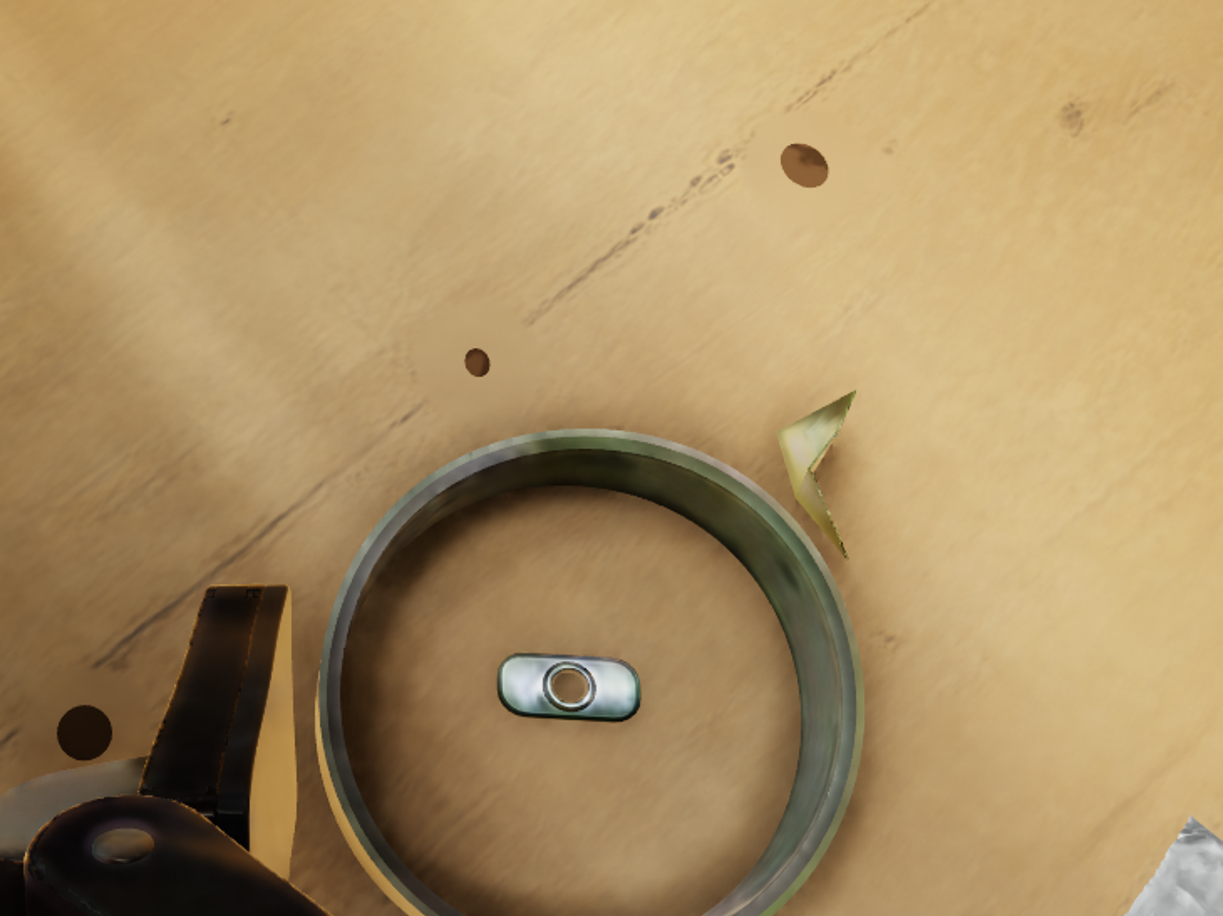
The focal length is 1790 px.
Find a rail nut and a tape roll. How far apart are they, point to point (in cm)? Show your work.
Rail nut: pixel (600, 679), depth ≈ 29.2 cm
Tape roll: pixel (818, 648), depth ≈ 28.1 cm
Offset across the image ≈ 3.4 cm
Depth offset = 29.2 − 28.1 = 1.1 cm
Straight-line distance = √(offset across the image² + depth offset²) = √(3.4² + 1.1²) = 3.6 cm
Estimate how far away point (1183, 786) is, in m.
0.287
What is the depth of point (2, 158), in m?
0.325
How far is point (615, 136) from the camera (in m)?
0.323
